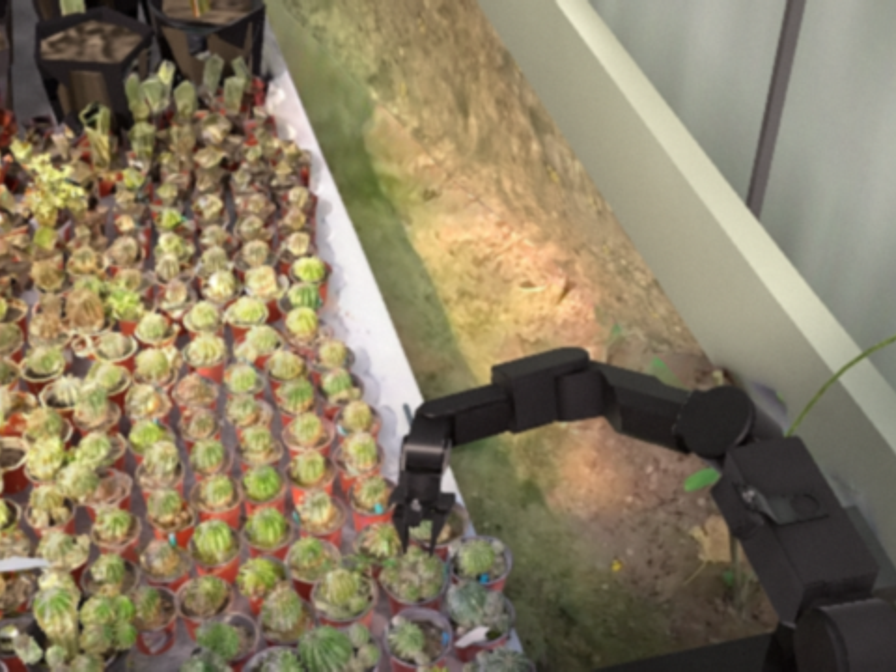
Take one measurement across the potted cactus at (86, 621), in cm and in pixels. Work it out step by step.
True size: about 16.9 cm
Edge pixels: (31, 621), (134, 621)
Apparent size = 134 - 31 = 103 px
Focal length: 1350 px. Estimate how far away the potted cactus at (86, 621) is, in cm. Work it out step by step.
Depth = focal length * true size / apparent size = 1350 * 16.9 / 103 = 221.5 cm
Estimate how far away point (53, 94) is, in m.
3.323
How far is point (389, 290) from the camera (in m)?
3.775
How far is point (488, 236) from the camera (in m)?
3.962
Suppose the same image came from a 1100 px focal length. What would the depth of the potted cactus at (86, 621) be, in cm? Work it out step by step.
Depth = focal length * true size / apparent size = 1100 * 16.9 / 103 = 180.5 cm
